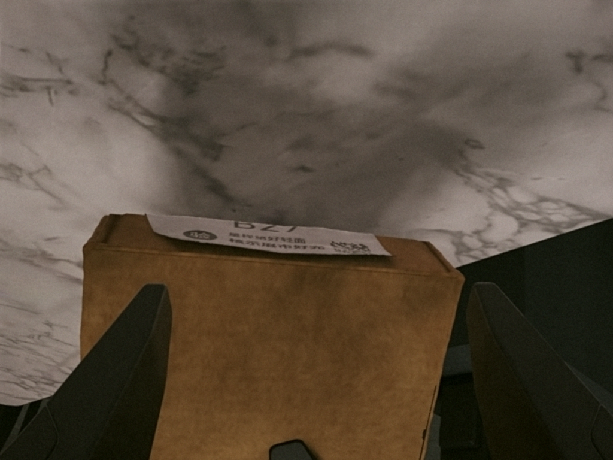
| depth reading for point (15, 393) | 69.3 cm |
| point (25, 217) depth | 36.1 cm |
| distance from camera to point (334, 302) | 19.9 cm |
